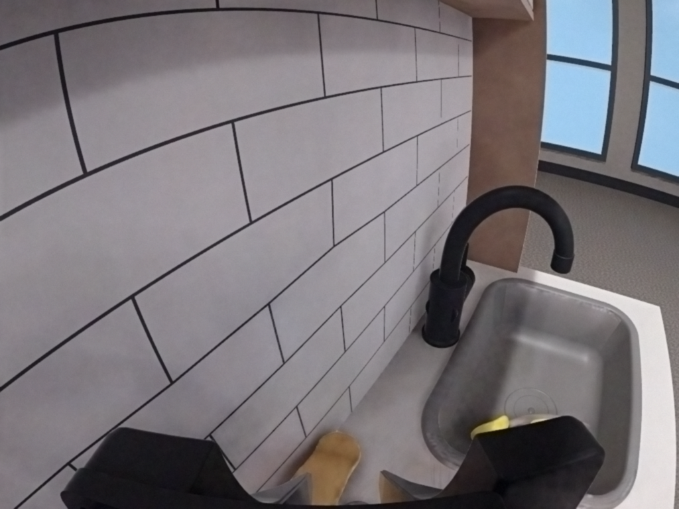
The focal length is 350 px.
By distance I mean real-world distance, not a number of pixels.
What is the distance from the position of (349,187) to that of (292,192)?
4.1cm

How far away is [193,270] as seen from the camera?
0.105 meters

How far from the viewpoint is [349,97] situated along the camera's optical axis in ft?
0.493

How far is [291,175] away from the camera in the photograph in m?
0.133

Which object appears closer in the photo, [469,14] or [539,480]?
[539,480]

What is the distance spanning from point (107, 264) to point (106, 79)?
1.90 inches

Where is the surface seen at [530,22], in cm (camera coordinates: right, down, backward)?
(18.1, -22.1, -24.6)

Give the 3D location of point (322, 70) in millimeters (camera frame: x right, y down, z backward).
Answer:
(-7, -75, -130)

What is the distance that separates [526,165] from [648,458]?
0.302m

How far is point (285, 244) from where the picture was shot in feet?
0.461

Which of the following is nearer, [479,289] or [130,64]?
[130,64]

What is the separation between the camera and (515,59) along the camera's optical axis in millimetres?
275

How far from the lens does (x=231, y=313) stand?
4.88 inches

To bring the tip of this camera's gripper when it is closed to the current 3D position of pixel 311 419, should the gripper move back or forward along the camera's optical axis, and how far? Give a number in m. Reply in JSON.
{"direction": "forward", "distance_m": 0.065}

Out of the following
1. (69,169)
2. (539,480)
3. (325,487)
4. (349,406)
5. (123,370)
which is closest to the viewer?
(539,480)

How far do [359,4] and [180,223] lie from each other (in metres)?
0.128

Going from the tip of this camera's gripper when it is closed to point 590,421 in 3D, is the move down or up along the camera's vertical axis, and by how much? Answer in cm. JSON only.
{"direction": "down", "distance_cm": 6.7}

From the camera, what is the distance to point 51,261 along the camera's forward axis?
6.5 centimetres

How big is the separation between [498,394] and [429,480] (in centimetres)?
15.9

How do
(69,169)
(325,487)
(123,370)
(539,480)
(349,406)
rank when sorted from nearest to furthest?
(539,480)
(69,169)
(123,370)
(325,487)
(349,406)

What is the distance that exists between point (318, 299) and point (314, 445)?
11.6 cm

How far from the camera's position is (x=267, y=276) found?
0.447 ft

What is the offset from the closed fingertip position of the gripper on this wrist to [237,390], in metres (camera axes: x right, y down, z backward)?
(-0.046, -0.043, -0.002)

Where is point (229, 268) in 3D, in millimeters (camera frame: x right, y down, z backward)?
(-38, 5, -118)

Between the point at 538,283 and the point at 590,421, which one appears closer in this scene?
the point at 590,421

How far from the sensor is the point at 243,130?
4.22 inches

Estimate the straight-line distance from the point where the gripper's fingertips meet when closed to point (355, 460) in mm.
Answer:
69
